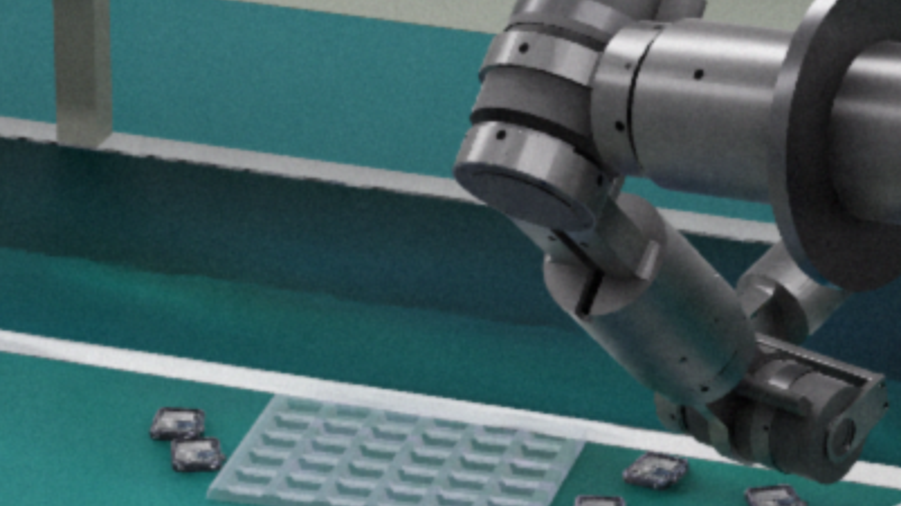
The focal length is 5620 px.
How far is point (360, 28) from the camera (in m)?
5.370
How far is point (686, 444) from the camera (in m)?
4.536
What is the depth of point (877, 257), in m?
3.806
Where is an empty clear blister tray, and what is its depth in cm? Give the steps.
Position in the image: (335, 464)
Edges: (238, 446), (561, 483)
Apparent size = sqrt((561 - 238)**2 + (483 - 446)**2) = 325 px
Physical size ~ 26.7 cm
Depth = focal length * physical size / apparent size = 5620 * 26.7 / 325 = 461.7 cm
